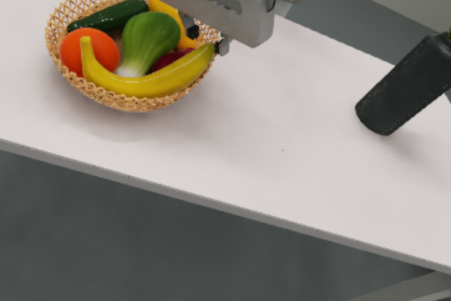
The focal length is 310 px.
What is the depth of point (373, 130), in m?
0.64
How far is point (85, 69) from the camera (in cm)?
38.2
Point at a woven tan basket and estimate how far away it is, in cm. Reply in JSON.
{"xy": [100, 98], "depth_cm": 40.0}
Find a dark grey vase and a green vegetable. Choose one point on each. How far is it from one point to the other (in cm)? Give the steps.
Dark grey vase: pixel (389, 104), depth ≈ 59.9 cm
Green vegetable: pixel (148, 30), depth ≈ 48.6 cm
Gap across the image ≈ 45.4 cm
Depth gap = 59.9 − 48.6 = 11.3 cm
Straight-line distance = √(gap across the image² + depth gap²) = √(45.4² + 11.3²) = 46.8 cm
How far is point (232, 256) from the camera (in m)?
1.15
